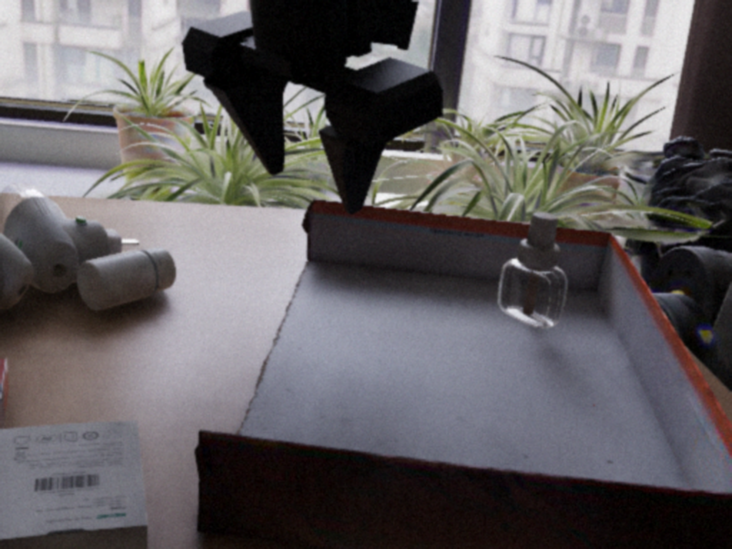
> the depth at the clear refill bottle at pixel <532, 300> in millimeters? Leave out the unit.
572
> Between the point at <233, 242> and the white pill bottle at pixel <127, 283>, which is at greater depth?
point at <233, 242>
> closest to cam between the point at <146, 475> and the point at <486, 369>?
point at <146, 475>
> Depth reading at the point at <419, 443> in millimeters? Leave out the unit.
436
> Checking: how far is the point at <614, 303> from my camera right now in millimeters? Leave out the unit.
605
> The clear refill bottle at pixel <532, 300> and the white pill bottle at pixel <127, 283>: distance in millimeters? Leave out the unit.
266
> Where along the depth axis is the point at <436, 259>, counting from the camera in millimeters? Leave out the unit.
659
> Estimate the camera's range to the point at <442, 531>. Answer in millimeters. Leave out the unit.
351
